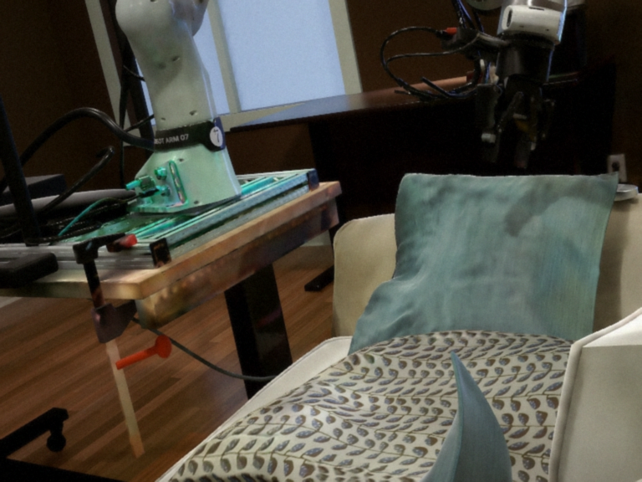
What's the distance to the blue pillow at pixel (x=476, y=448) from the camera position? In meters, please. Tell me briefly.

I'd estimate 0.46 meters.

Tell me if point (x=201, y=5) is nearer to the camera than 0.6 meters.

no

Are the camera and point (x=180, y=65) separated by more than 0.6 meters?

yes

Distance, the blue pillow at pixel (x=476, y=448) to point (x=411, y=88)? In meters, please. Tell me briefly.

roughly 0.83 meters

how far apart point (x=147, y=237) and point (x=585, y=182)
In meters, please. Tell me briefly.

That's roughly 0.71 meters.

Which of point (x=411, y=88) or point (x=257, y=205) is the shorter distance from the camera? Tell me briefly.

The nearer one is point (x=411, y=88).

how far is it point (x=201, y=5) to point (x=257, y=205)
In meters, please. Tell me briefly.

About 0.37 meters, straight-line.

Of point (x=585, y=182) and point (x=276, y=363), which sits deeper in the scene? Tell me briefly.

It's point (x=276, y=363).

